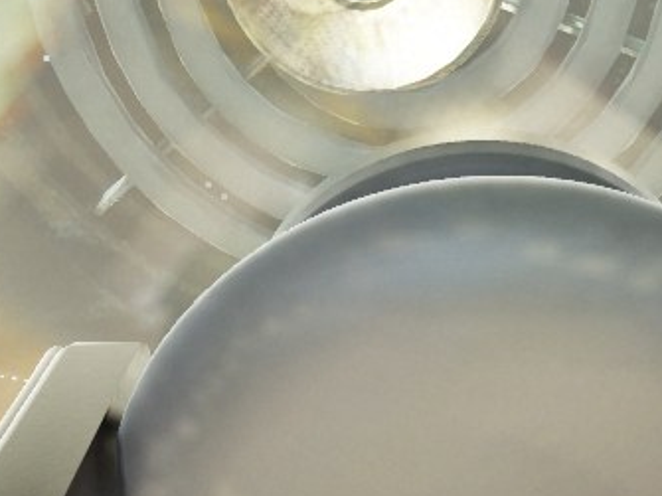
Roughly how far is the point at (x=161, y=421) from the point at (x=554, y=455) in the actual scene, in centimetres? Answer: A string stretched from the point at (x=161, y=421) to the point at (x=554, y=455) would measure 2.5 centimetres.
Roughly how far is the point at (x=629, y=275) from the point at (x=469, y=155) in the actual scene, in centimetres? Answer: A string stretched from the point at (x=629, y=275) to the point at (x=469, y=155) would measure 2.6 centimetres.
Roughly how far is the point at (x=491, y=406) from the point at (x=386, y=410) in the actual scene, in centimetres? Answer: A string stretched from the point at (x=491, y=406) to the point at (x=386, y=410) would measure 0.6 centimetres.
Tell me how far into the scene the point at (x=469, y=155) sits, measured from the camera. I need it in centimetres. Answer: From the viewpoint of this photo, the point at (x=469, y=155) is 9.6 centimetres away.
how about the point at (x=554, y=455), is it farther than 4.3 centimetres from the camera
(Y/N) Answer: Y
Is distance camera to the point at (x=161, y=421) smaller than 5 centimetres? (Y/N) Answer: N
